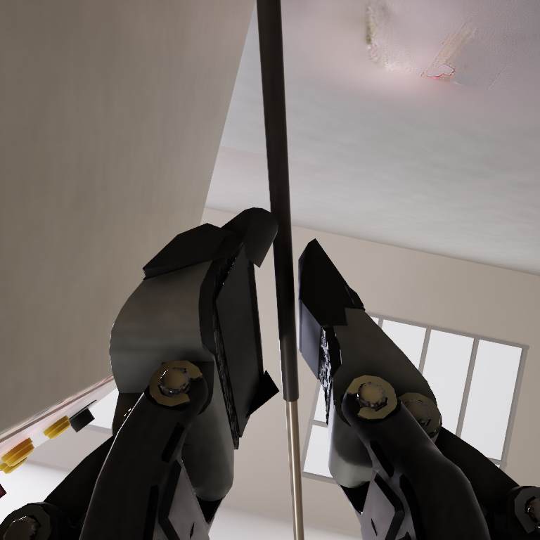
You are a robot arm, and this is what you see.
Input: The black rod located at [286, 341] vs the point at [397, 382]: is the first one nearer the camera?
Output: No.
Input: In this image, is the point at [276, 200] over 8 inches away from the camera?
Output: No.
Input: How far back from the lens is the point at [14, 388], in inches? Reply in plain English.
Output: Estimated at 12.7 inches.
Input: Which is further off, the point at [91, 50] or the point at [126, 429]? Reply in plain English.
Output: The point at [91, 50] is farther.
